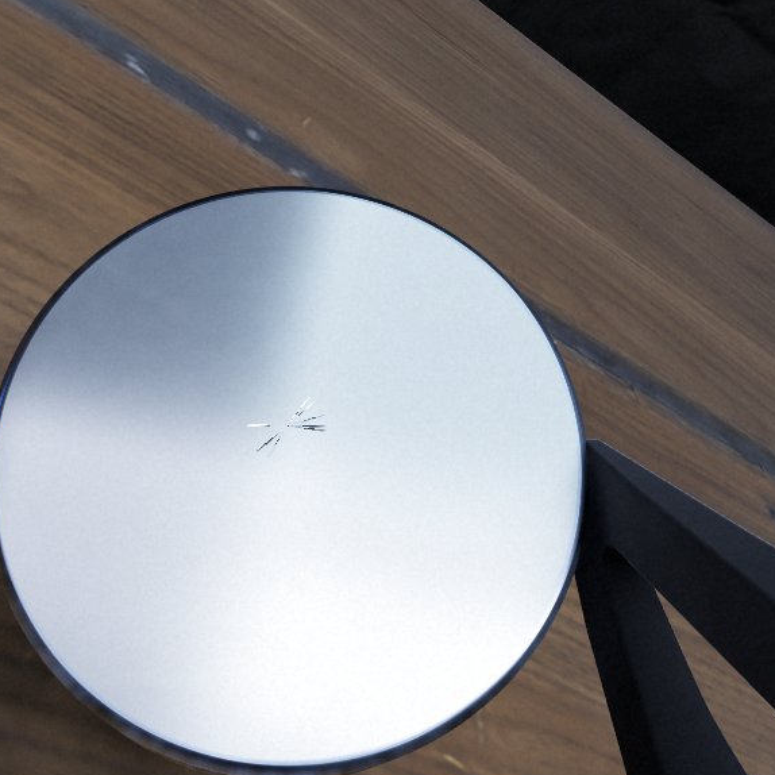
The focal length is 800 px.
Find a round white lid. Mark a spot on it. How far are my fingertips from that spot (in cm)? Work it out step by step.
Where the fingertips would meet: pixel (284, 469), depth ≈ 11.6 cm
Round white lid: pixel (339, 454), depth ≈ 10.8 cm
Ahead = object depth - fingertip depth = 10.8 - 11.6 = -0.8 cm
Right of the fingertips ≈ 0.7 cm
Down from the fingertips ≈ -0.4 cm
Straight-line distance = √(ahead² + right² + down²) = √((-0.8)² + 0.7² + (-0.4)²) = 1.1 cm
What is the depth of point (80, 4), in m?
0.302
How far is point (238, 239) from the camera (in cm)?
12.5
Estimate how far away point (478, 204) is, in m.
0.381
